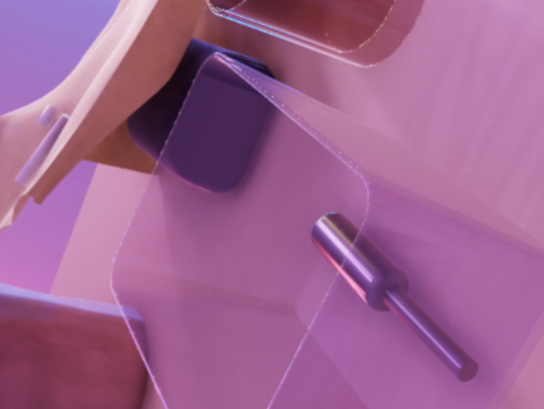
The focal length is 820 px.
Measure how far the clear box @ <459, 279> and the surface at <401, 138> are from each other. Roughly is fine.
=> Roughly 12 cm.
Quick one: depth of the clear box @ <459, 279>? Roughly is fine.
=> Roughly 22 cm.
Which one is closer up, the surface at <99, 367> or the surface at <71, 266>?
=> The surface at <99, 367>.
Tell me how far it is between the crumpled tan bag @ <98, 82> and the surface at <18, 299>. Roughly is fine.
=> Roughly 13 cm.
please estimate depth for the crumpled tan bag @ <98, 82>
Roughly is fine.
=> Roughly 39 cm.
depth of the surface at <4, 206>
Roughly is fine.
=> Roughly 45 cm.
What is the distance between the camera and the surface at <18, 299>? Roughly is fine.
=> Roughly 45 cm.
